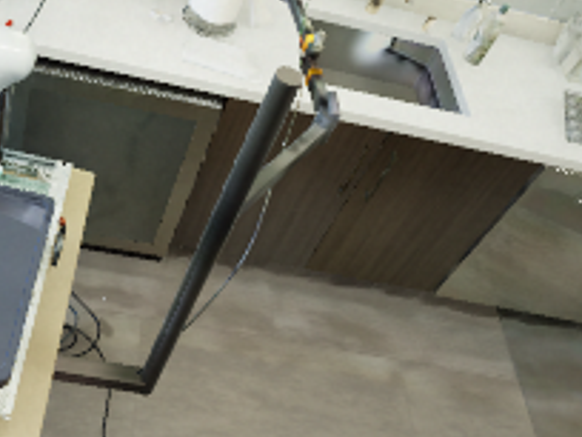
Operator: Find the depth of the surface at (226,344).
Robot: The estimated depth of the surface at (226,344) from the camera is 2.58 m.
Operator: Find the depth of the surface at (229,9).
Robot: The estimated depth of the surface at (229,9) from the camera is 2.12 m.
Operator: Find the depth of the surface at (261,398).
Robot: The estimated depth of the surface at (261,398) from the camera is 2.50 m.
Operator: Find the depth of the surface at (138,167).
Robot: The estimated depth of the surface at (138,167) from the camera is 2.23 m.
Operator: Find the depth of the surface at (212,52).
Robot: The estimated depth of the surface at (212,52) from the camera is 2.10 m.
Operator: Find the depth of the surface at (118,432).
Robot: The estimated depth of the surface at (118,432) from the camera is 2.25 m.
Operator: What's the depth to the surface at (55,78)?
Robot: The depth of the surface at (55,78) is 1.93 m.
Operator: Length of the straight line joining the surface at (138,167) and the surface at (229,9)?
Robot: The distance from the surface at (138,167) to the surface at (229,9) is 0.55 m.
